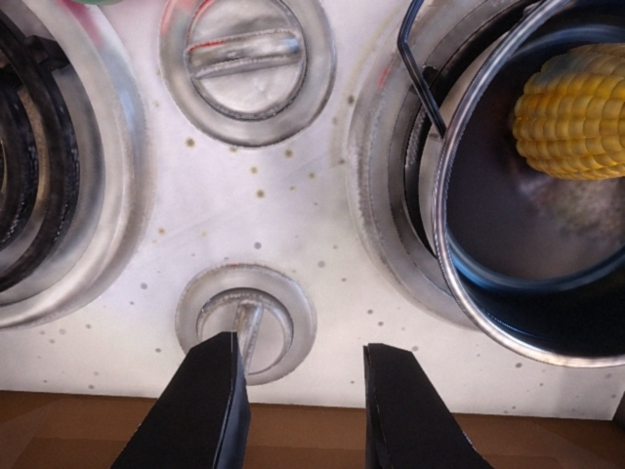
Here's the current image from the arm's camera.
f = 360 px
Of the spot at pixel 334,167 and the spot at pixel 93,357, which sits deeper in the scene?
The spot at pixel 93,357 is further away.
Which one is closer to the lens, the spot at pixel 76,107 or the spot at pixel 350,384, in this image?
The spot at pixel 76,107 is closest.
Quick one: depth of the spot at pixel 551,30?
98mm from the camera.
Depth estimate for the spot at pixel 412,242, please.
131mm or so.
